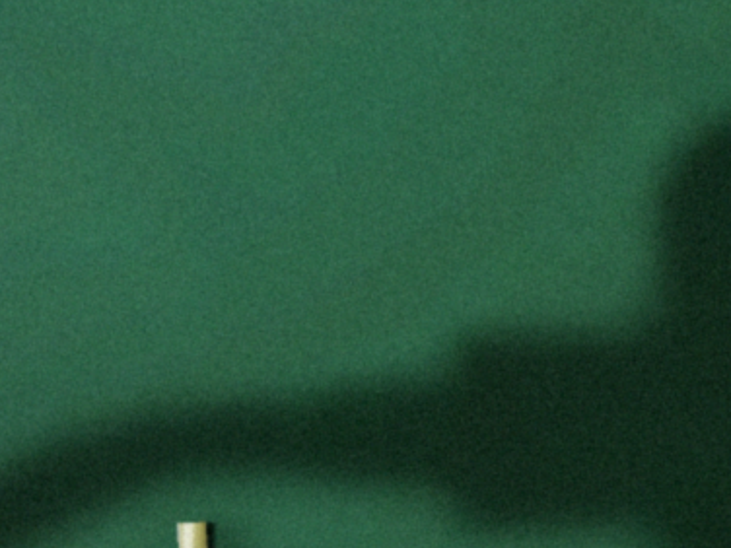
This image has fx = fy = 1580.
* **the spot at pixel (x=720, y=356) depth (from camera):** 11.5 centimetres.
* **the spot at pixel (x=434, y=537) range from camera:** 11.1 centimetres.
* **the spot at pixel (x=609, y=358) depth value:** 11.4 centimetres.
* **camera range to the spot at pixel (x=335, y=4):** 11.6 centimetres.
